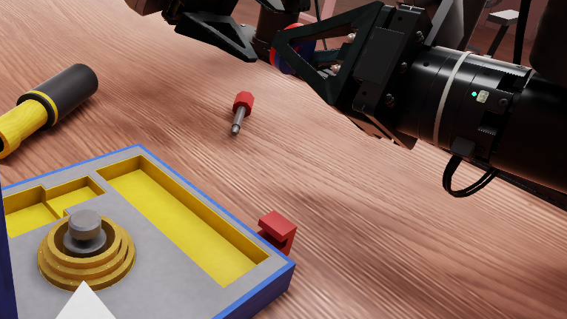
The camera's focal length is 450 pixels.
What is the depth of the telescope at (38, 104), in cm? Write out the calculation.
Physical size ≈ 4.0 cm
Endpoints: (29, 90), (52, 125)
Size in the image = sqrt((52 - 29)^2 + (125 - 90)^2) = 42 px
Depth = focal length * physical size / size in the image = 450 * 4.0 / 42 = 42.9 cm
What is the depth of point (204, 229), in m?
0.34
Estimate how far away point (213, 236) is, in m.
0.34
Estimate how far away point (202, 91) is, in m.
0.59
